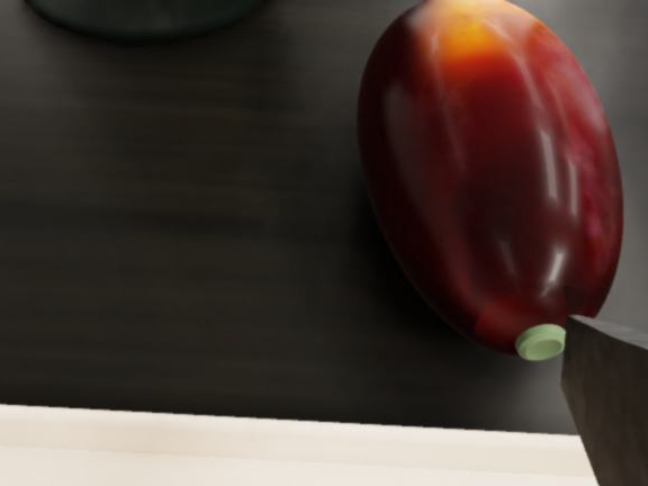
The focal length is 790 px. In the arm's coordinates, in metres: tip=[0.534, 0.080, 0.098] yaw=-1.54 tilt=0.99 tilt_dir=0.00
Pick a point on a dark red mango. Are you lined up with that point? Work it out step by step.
Dark red mango: at (435, 108)
Spot straight below the gripper: below the picture
Error right in the picture ~ 0.043 m
Error up in the picture ~ 0.097 m
Picture right, in the arm's axes = (cos(yaw), sin(yaw)) = (cos(-1.54), sin(-1.54)) = (0.031, -1.000)
Picture up, in the arm's axes = (-sin(yaw), cos(yaw)) = (1.000, 0.031)
Move = error right * picture right + error up * picture up = 0.043 * (0.031, -1.000) + 0.097 * (1.000, 0.031) = (0.098, -0.040) m
Target = tip + move = (0.534, 0.080) + (0.098, -0.040) = (0.632, 0.040) m
Distance to move = sqrt(0.098**2 + (-0.040)**2) = 0.106 m
Lined up (within 0.02 m)? 0.106 >= 0.02, so no
